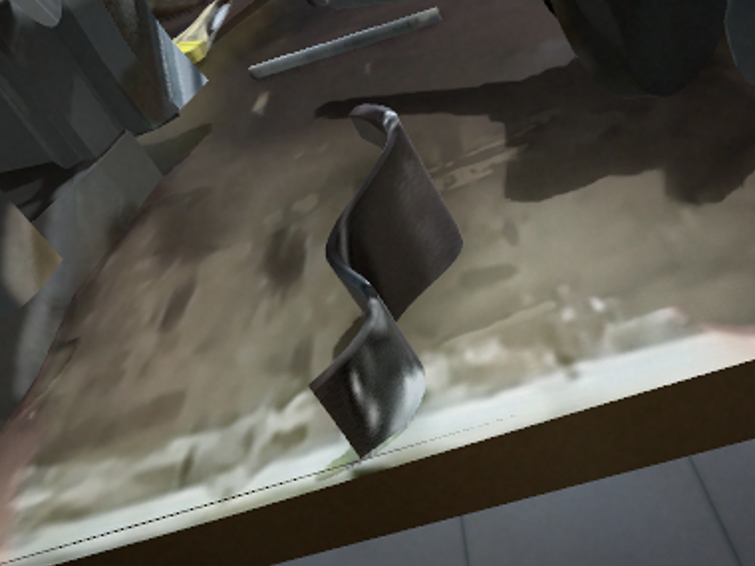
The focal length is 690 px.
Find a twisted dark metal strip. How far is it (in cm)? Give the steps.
Position in the image: (398, 239)
Opposite edges: (356, 452), (412, 145)
Apparent span = sqrt((412 - 356)^2 + (452 - 145)^2) = 312 px
Real span: about 7.5 cm
Distance = focal length * real span / apparent span = 690 * 7.5 / 312 = 16.6 cm
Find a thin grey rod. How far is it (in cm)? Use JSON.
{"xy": [404, 28], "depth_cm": 34.1}
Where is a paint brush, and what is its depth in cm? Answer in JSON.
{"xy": [193, 34], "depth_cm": 46.0}
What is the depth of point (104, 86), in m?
0.297
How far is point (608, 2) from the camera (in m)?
0.170
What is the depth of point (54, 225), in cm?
26.0
